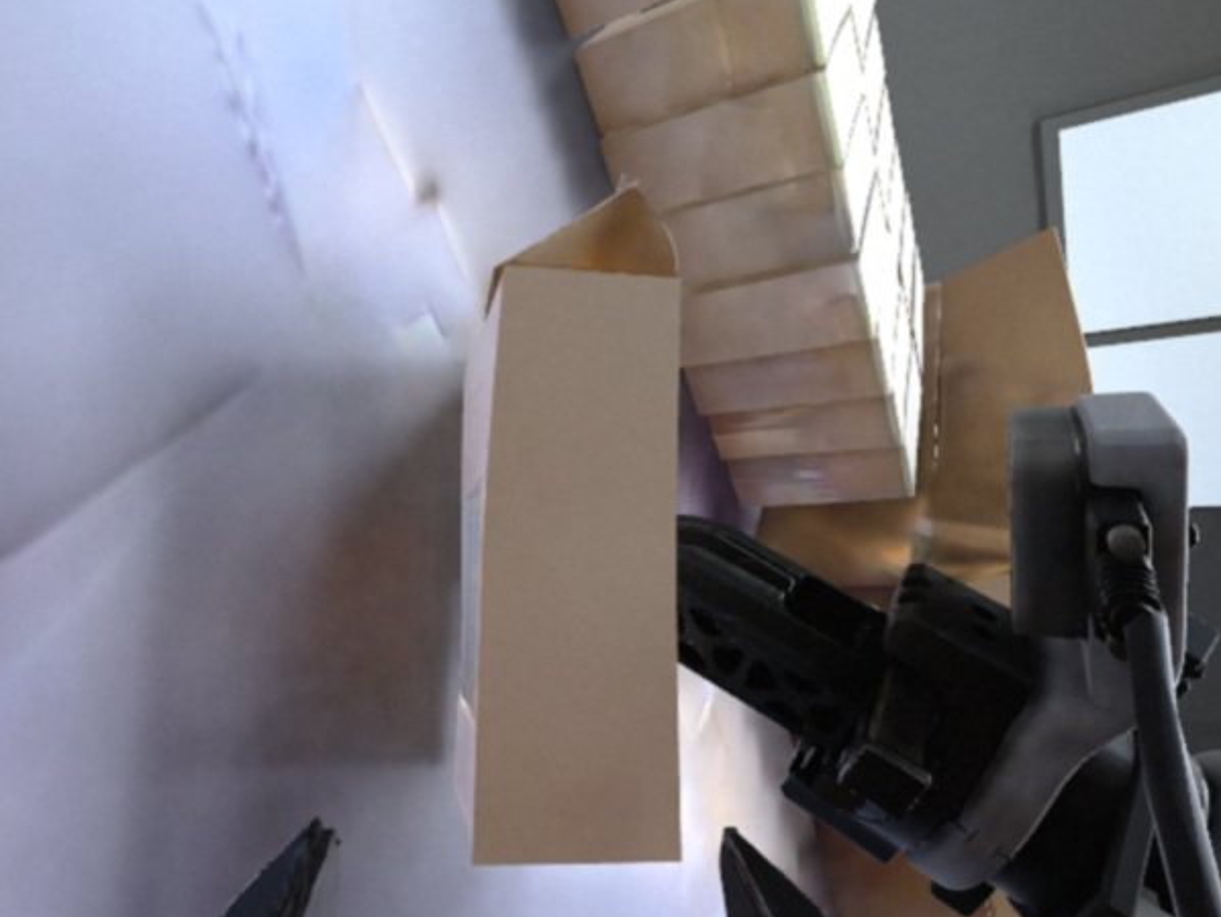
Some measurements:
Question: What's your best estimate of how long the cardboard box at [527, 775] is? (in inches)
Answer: approx. 4.6 inches

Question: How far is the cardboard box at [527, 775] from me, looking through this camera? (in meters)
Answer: approx. 0.133 meters

